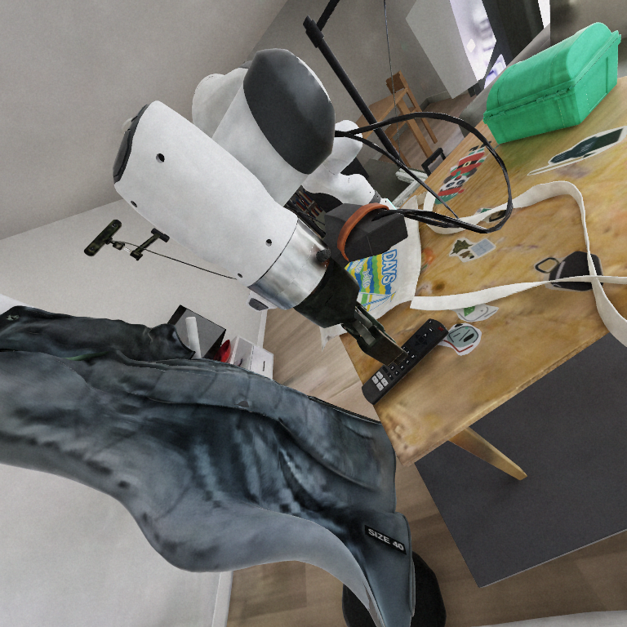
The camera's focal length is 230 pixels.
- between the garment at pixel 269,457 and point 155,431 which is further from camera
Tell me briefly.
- The garment at pixel 269,457 is farther.
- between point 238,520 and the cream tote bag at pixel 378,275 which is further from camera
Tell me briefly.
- The cream tote bag at pixel 378,275 is farther.
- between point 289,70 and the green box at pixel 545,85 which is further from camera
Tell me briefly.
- The green box at pixel 545,85 is farther.
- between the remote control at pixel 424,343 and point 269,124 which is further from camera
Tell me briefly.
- The remote control at pixel 424,343 is farther.
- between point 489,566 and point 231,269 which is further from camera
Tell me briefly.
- Point 489,566 is farther.
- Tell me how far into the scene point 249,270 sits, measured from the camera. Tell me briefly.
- 201 mm or so.
